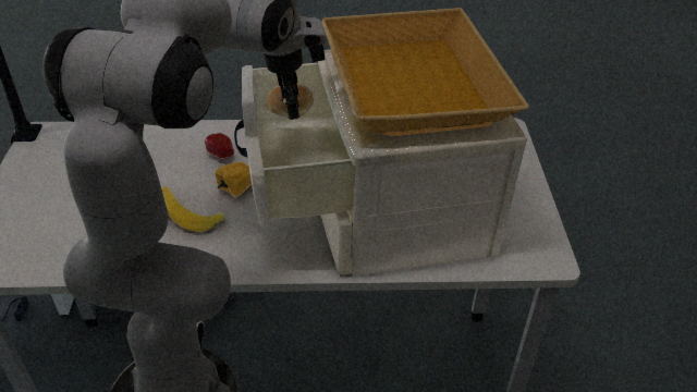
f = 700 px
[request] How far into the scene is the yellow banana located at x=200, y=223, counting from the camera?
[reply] 160 centimeters
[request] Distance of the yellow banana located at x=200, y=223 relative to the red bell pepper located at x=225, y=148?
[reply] 26 centimeters
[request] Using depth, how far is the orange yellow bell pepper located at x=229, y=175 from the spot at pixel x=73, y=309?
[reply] 106 centimeters
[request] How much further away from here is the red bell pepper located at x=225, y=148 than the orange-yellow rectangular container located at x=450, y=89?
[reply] 32 centimeters
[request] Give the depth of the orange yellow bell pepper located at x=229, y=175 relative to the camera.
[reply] 167 centimeters
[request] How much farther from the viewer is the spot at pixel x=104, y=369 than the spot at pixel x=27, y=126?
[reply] 34 centimeters
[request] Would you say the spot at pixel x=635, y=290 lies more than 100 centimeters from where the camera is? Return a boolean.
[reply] true
